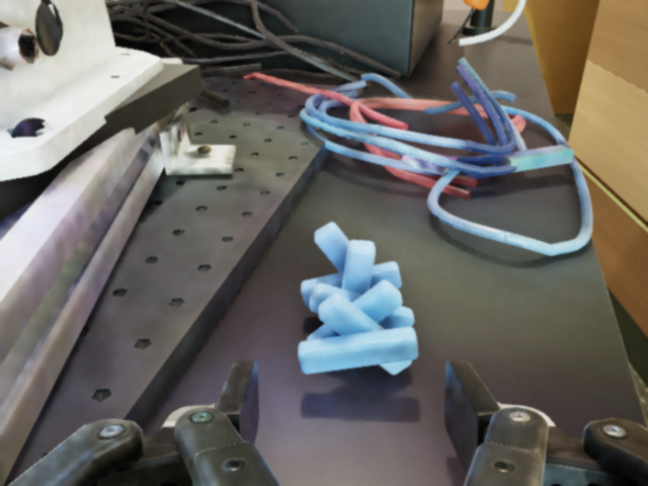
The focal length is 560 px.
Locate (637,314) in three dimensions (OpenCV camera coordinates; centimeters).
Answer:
(65.5, 14.9, 117.7)

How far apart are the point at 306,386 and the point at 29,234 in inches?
4.15

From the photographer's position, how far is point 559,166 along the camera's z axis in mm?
367

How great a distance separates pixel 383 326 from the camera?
0.697ft

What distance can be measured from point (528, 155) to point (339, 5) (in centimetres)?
28.0

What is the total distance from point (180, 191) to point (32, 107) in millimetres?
90

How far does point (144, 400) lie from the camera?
7.23 inches

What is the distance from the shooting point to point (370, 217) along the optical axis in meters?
0.31

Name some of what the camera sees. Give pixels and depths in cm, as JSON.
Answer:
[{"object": "light blue bars", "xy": [390, 343], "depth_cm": 18.5}, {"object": "cable", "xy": [332, 93], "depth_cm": 40.5}]

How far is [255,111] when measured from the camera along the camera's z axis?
0.43 m

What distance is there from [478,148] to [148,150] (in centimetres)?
19.2

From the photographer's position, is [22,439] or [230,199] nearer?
[22,439]

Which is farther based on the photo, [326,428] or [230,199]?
[230,199]

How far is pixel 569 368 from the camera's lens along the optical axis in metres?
0.21

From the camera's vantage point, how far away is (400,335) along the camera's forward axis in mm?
186

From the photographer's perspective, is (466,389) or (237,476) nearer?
(237,476)

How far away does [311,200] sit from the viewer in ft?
1.07

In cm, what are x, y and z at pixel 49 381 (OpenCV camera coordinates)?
(-8.6, 4.3, 17.7)
